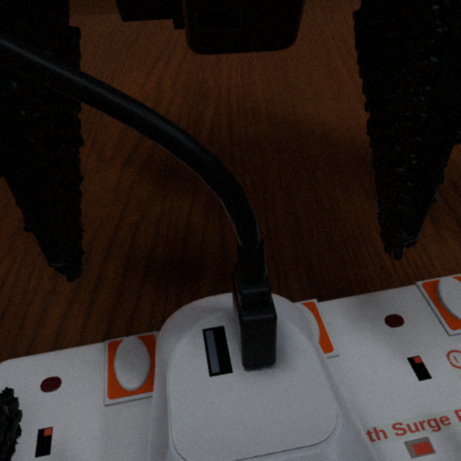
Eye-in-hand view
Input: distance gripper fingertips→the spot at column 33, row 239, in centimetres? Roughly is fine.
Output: ~17 centimeters
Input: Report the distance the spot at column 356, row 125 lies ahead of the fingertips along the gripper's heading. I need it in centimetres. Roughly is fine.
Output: ~21 centimeters
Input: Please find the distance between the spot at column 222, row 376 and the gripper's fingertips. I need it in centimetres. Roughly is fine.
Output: ~1 centimeter
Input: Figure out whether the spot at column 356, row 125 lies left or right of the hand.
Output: Right
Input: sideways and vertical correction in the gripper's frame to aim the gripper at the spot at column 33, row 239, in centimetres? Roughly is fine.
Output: 9 centimeters to the left, 3 centimeters down
